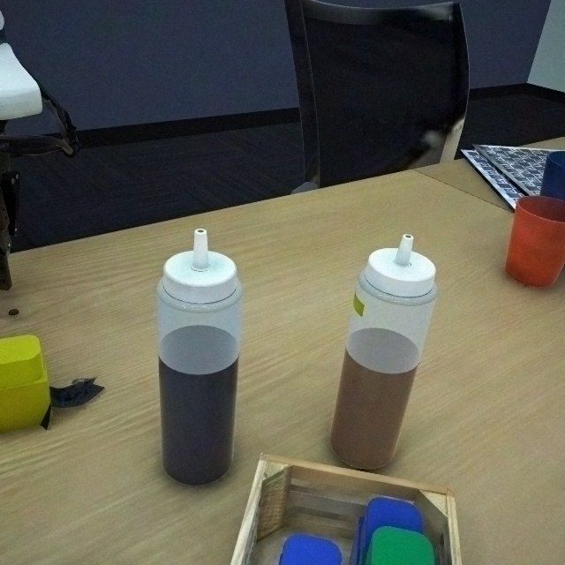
Depth of the squeeze bottle at (203, 432) from the viewer? -> 13.7 inches
Depth of the calibration board at (478, 161) from the viewer? -> 40.1 inches
Depth of the orange cup at (538, 246) from the viewer? -> 24.4 inches
